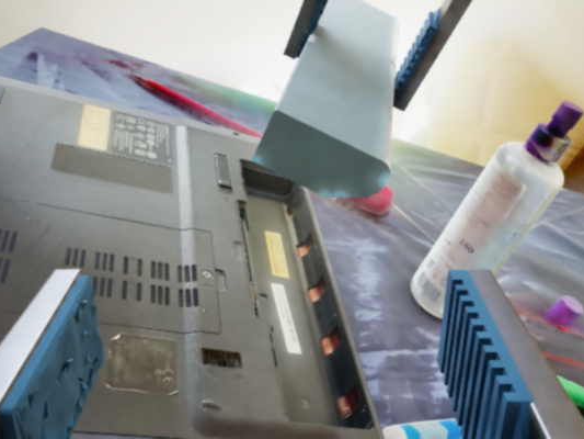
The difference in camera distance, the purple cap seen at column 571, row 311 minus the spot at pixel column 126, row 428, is 259 millimeters.
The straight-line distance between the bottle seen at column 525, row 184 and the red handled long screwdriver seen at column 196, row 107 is 294 millimeters.
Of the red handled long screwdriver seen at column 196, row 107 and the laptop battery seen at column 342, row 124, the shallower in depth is the laptop battery.
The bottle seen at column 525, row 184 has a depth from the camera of 395 millimeters.
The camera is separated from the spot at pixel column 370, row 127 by 230 millimeters.
